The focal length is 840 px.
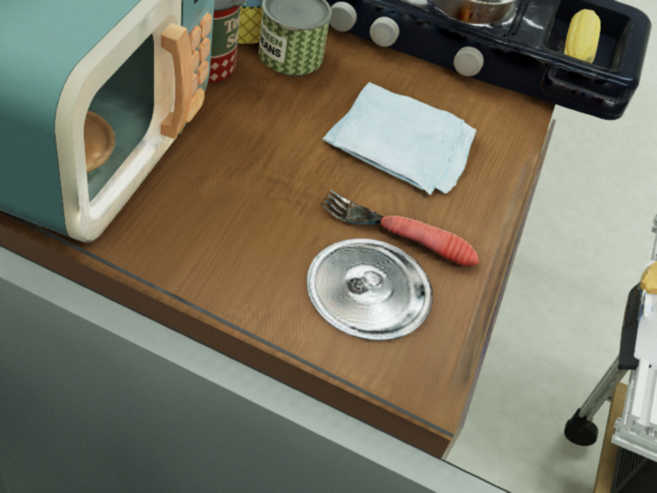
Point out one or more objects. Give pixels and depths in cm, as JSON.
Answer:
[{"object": "silver pot lid", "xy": [375, 287], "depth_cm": 61.7}, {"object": "yellow food", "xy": [589, 33], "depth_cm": 82.3}, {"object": "light blue cloth", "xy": [435, 141], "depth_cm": 74.3}, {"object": "red handled fork", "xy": [440, 246], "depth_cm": 64.9}]

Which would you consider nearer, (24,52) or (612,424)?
(24,52)

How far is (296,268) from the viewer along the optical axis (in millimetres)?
633

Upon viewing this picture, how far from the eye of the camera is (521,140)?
0.775 m

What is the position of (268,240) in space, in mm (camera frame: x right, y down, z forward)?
(-47, -4, 647)

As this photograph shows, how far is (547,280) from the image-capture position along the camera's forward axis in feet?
5.429

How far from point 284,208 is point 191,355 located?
146 millimetres

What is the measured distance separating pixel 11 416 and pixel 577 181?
1410 millimetres

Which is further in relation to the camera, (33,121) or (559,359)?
(559,359)

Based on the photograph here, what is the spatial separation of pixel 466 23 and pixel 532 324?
877mm

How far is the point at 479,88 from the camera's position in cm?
81.9

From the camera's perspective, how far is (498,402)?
1.447 meters

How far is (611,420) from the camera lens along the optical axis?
1.249 m

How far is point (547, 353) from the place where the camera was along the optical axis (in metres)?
1.533

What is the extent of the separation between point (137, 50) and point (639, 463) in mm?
824

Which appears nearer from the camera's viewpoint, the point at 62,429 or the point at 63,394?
the point at 63,394

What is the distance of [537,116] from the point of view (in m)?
0.803

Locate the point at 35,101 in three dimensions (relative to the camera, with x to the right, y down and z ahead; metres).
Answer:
(-0.178, -0.088, 0.509)
